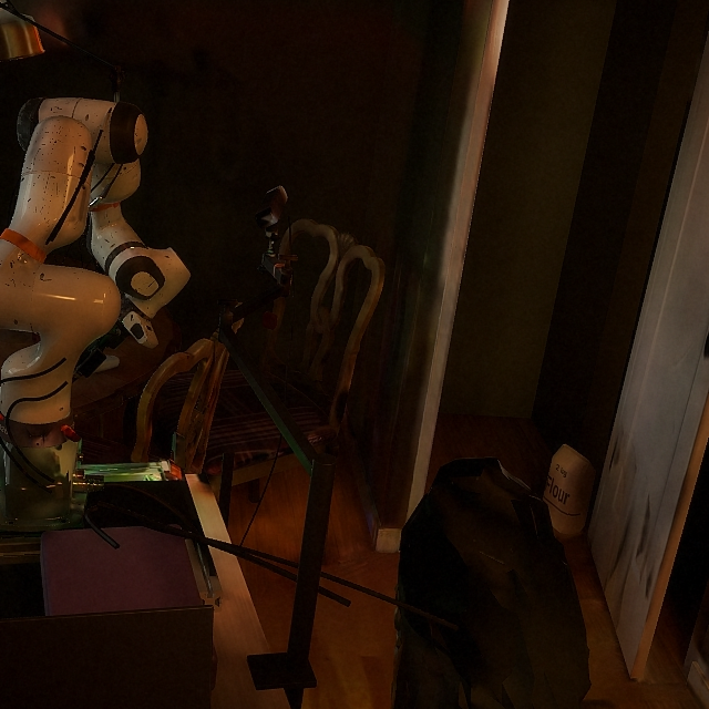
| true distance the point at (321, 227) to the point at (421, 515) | 137 cm |
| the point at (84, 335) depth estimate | 185 cm |
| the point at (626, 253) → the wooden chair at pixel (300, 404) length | 120 cm |
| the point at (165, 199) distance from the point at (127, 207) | 13 cm |
